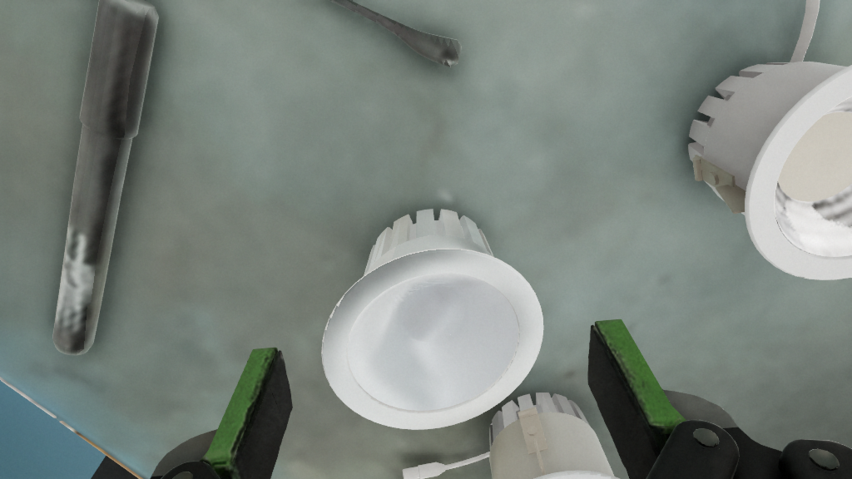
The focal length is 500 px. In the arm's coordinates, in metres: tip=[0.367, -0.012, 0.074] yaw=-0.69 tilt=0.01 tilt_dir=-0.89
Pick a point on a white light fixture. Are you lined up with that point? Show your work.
White light fixture: at (428, 304)
Spot straight below the gripper: (434, 319)
Error right in the image ≈ -0.002 m
Error up in the image ≈ 0.005 m
Image right, in the arm's axes = (cos(yaw), sin(yaw)) = (cos(-0.69), sin(-0.69)) = (0.771, -0.637)
Image up, in the arm's axes = (-sin(yaw), cos(yaw)) = (0.637, 0.771)
Move = error right * image right + error up * image up = -0.002 * (0.771, -0.637) + 0.005 * (0.637, 0.771) = (0.002, 0.005) m
New position = tip + move = (0.367, -0.012) + (0.002, 0.005) = (0.369, -0.007) m
Length of the move = sqrt(0.002^2 + 0.005^2) = 0.005 m
Lined up (within 0.02 m)? 0.005 < 0.02, so yes
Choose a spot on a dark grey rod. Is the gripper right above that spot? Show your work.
Dark grey rod: at (73, 334)
Spot straight below the gripper: (434, 319)
Error right in the image ≈ -0.146 m
Error up in the image ≈ -0.015 m
Image right, in the arm's axes = (cos(yaw), sin(yaw)) = (cos(-0.69), sin(-0.69)) = (0.771, -0.637)
Image up, in the arm's axes = (-sin(yaw), cos(yaw)) = (0.637, 0.771)
Move = error right * image right + error up * image up = -0.146 * (0.771, -0.637) + (-0.015) * (0.637, 0.771) = (-0.122, 0.081) m
New position = tip + move = (0.367, -0.012) + (-0.122, 0.081) = (0.245, 0.069) m
Length of the move = sqrt((-0.122)^2 + 0.081^2) = 0.146 m
Lined up (within 0.02 m)? 0.146 >= 0.02, so no
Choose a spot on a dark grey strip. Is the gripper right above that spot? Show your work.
Dark grey strip: at (432, 51)
Spot straight below the gripper: (434, 319)
Error right in the image ≈ 0.007 m
Error up in the image ≈ 0.080 m
Image right, in the arm's axes = (cos(yaw), sin(yaw)) = (cos(-0.69), sin(-0.69)) = (0.771, -0.637)
Image up, in the arm's axes = (-sin(yaw), cos(yaw)) = (0.637, 0.771)
Move = error right * image right + error up * image up = 0.007 * (0.771, -0.637) + 0.080 * (0.637, 0.771) = (0.056, 0.057) m
New position = tip + move = (0.367, -0.012) + (0.056, 0.057) = (0.423, 0.045) m
Length of the move = sqrt(0.056^2 + 0.057^2) = 0.080 m
Lined up (within 0.02 m)? 0.080 >= 0.02, so no
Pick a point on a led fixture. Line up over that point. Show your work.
Led fixture: at (548, 443)
Spot straight below the gripper: (434, 319)
Error right in the image ≈ 0.042 m
Error up in the image ≈ -0.074 m
Image right, in the arm's axes = (cos(yaw), sin(yaw)) = (cos(-0.69), sin(-0.69)) = (0.771, -0.637)
Image up, in the arm's axes = (-sin(yaw), cos(yaw)) = (0.637, 0.771)
Move = error right * image right + error up * image up = 0.042 * (0.771, -0.637) + (-0.074) * (0.637, 0.771) = (-0.015, -0.084) m
New position = tip + move = (0.367, -0.012) + (-0.015, -0.084) = (0.352, -0.096) m
Length of the move = sqrt((-0.015)^2 + (-0.084)^2) = 0.085 m
Lined up before the move (within 0.02 m)? 0.085 >= 0.02, so no
